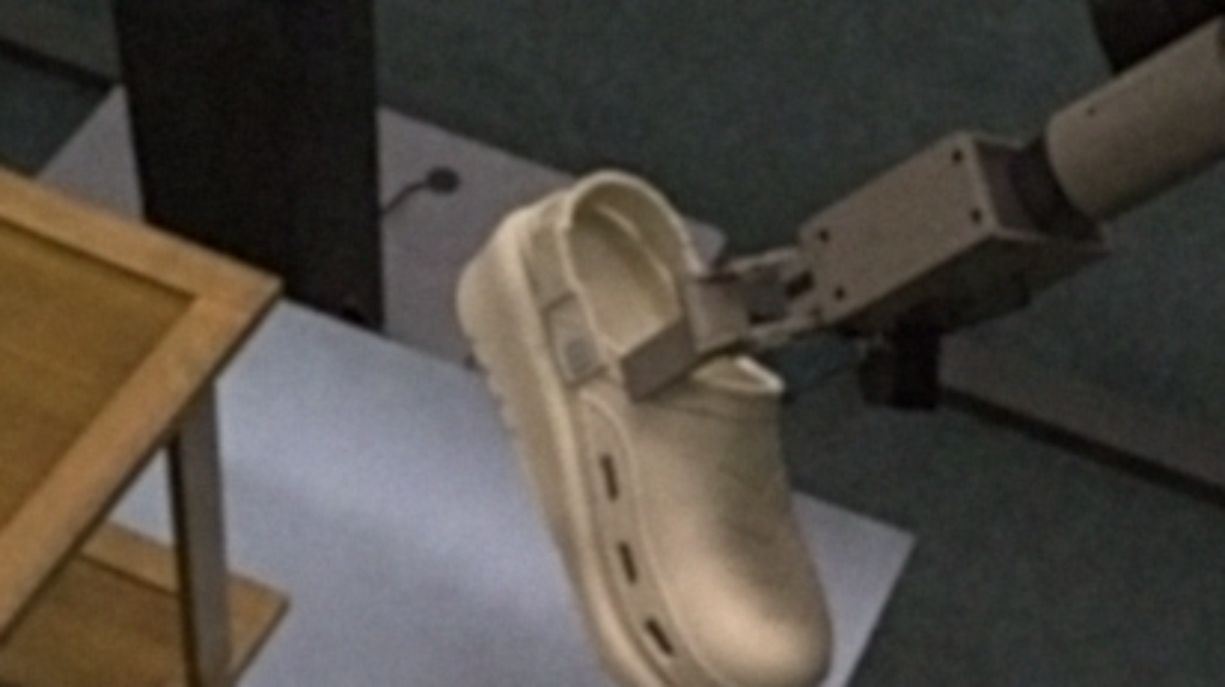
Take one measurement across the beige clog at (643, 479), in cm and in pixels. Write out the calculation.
Real size: about 10.3 cm
Edges: (544, 520), (775, 427)
Size in the image = sqrt((775 - 544)^2 + (520 - 427)^2) = 249 px
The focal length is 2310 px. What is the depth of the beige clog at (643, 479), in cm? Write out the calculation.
Distance = focal length * real size / size in the image = 2310 * 10.3 / 249 = 95.6 cm
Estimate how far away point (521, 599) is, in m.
1.170
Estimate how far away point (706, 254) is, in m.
1.792
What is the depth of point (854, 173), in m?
2.303
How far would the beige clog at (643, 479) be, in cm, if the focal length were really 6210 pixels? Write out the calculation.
Distance = focal length * real size / size in the image = 6210 * 10.3 / 249 = 256.9 cm
